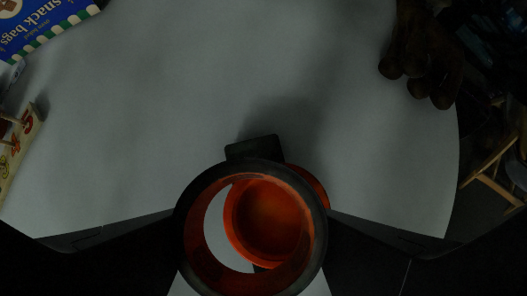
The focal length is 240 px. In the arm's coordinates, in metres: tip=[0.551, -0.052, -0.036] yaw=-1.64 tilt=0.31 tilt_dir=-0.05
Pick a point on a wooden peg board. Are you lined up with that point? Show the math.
Wooden peg board: pixel (3, 185)
Where the gripper would land: (251, 216)
Offset right in the image ≈ -0.396 m
Offset up in the image ≈ 0.003 m
Image right, in the arm's axes = (cos(yaw), sin(yaw)) = (cos(-1.64), sin(-1.64)) = (-0.069, -0.998)
Image up, in the arm's axes = (-sin(yaw), cos(yaw)) = (0.998, -0.069)
Move = offset right · image right + offset up · image up = -0.396 · (-0.069, -0.998) + 0.003 · (0.998, -0.069) = (0.030, 0.395) m
Goal = tip + move = (0.551, -0.052) + (0.030, 0.395) = (0.581, 0.343) m
Distance to move = √(0.030² + 0.395²) = 0.396 m
Lined up (within 0.02 m)? 0.396 ≥ 0.02, so no
